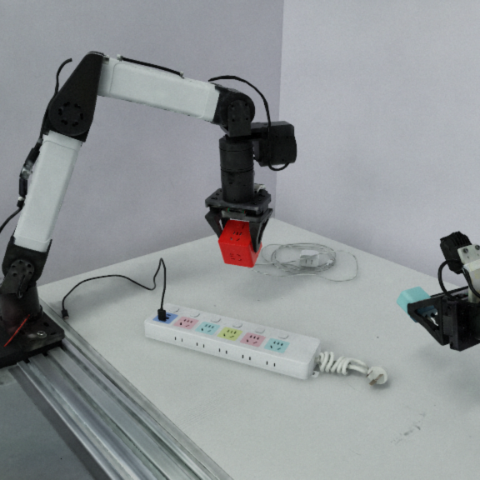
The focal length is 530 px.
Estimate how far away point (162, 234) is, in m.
1.29
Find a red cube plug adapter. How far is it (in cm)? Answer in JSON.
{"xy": [243, 251], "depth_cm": 93.4}
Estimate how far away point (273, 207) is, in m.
1.54
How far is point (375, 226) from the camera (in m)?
1.29
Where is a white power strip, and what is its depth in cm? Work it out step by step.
Position in the image: (191, 326)
Edge pixels: (146, 318), (387, 378)
Size in the image = √((387 - 146)² + (378 - 318)²) = 248 px
Physical size ≈ 41.2 cm
Distance = focal length · physical size / size in the image = 530 · 41.2 / 248 = 88.0 cm
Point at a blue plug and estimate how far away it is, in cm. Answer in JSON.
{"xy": [421, 293], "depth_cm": 77.8}
